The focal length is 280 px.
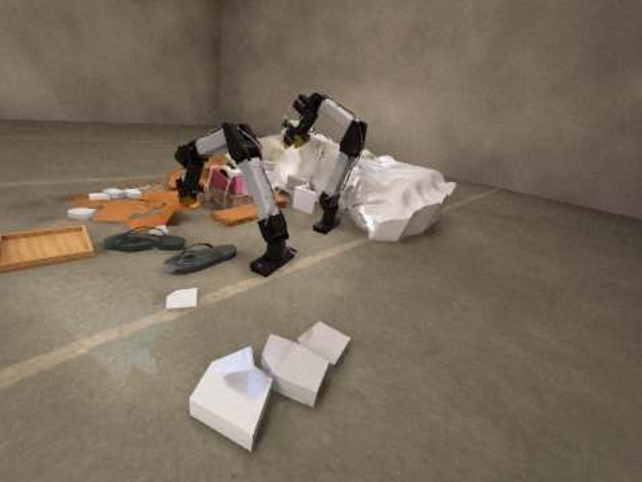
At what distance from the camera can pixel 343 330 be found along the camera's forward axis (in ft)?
2.41

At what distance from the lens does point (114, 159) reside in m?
1.78

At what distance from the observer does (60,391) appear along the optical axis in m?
0.45

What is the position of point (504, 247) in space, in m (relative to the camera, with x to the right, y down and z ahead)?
(0.950, 0.030, 1.552)

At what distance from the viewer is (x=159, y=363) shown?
540 millimetres

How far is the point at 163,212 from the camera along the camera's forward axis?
1.10m

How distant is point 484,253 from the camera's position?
1.41m

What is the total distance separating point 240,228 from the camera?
1175 mm

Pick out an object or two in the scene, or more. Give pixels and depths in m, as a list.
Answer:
- wooden tray [40,259]: 0.712 m
- brown sheet [167,213]: 1.077 m
- white foam offcut [225,383]: 0.485 m
- grey flip flop [127,238]: 0.881 m
- loose long sheet [113,213]: 1.073 m

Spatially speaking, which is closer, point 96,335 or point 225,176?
point 96,335

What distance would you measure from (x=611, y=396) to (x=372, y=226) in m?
0.85

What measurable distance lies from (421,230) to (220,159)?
1296 millimetres

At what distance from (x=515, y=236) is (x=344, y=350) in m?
1.58

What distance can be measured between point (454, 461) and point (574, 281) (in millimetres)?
1187

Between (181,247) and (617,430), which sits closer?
(617,430)

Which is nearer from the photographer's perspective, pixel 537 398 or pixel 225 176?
pixel 537 398

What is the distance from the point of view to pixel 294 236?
1.20 metres

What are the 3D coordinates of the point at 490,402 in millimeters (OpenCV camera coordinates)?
(353, 341, 626)
